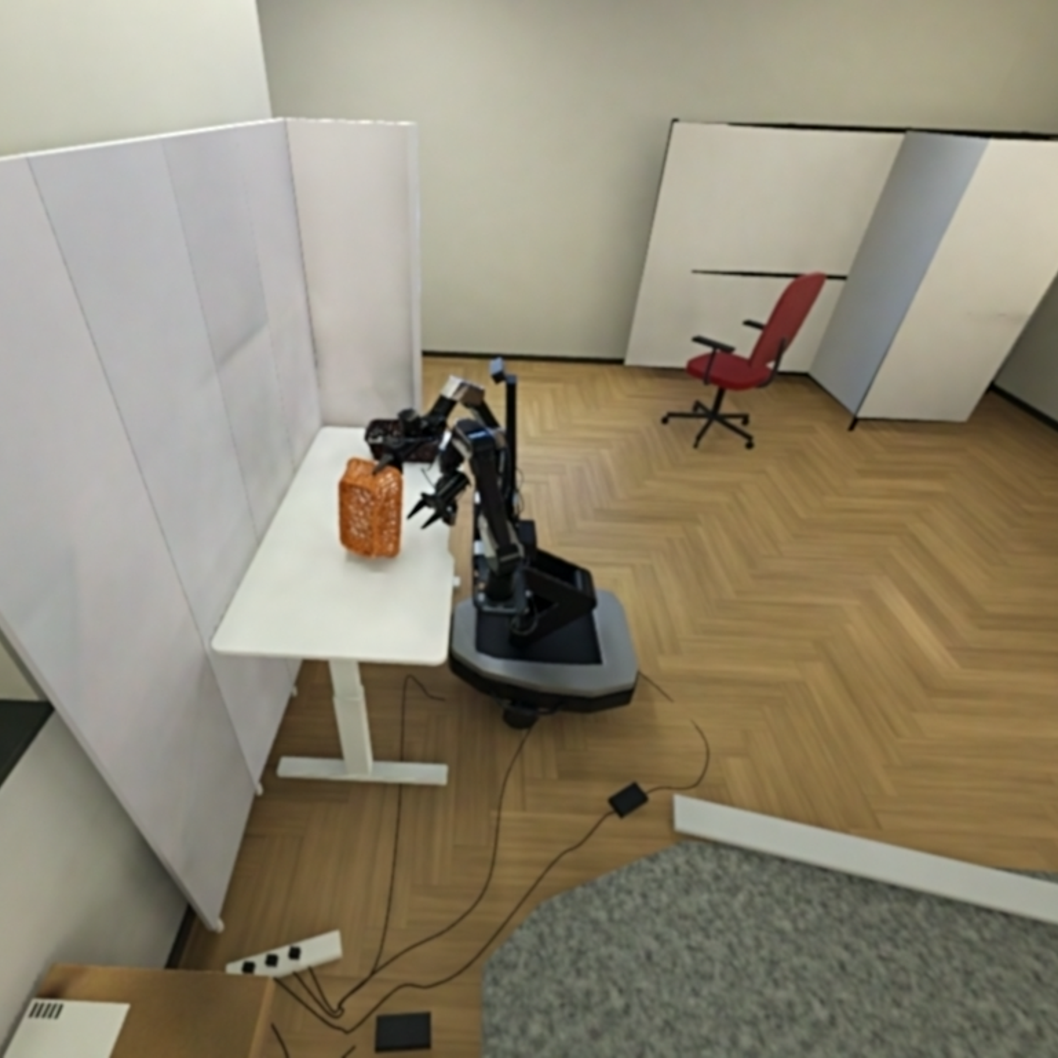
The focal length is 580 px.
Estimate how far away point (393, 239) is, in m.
2.000
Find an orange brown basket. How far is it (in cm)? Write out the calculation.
Location: (351, 478)
Endpoints: (370, 460), (370, 557)
Span in the image = 557 - 460 = 97 px
True span ~ 28.5 cm
Distance = focal length * true span / span in the image = 580 * 28.5 / 97 = 170.4 cm
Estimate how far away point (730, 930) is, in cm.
165.7
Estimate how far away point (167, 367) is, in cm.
122.8
